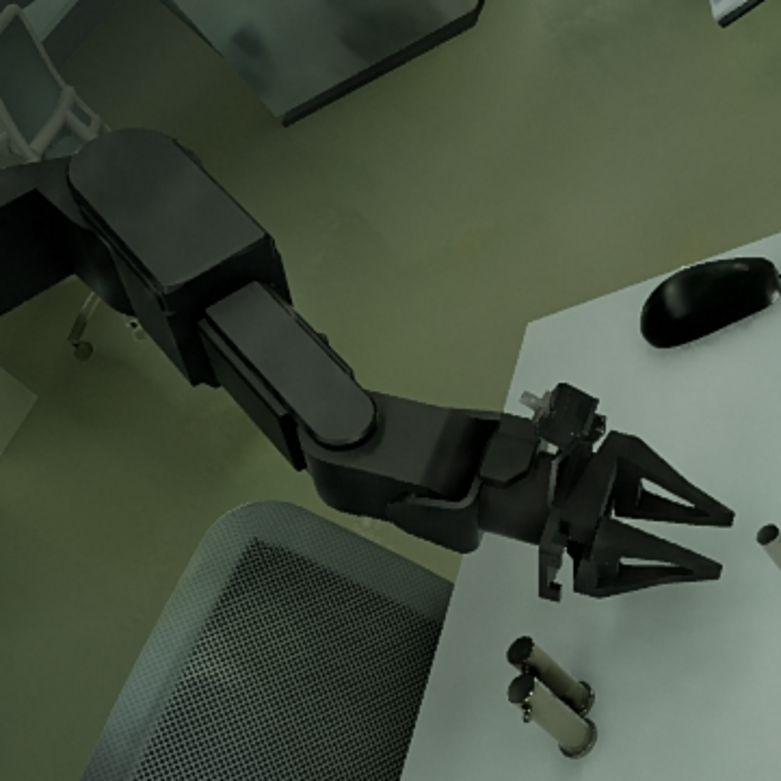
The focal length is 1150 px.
> In the real world, how wide is the black corded computer mouse @ x=721, y=303? (Unit: cm) Digits only.
5.3
> how long is the black corded computer mouse @ x=721, y=303
(Unit: cm) Digits only.
11.4
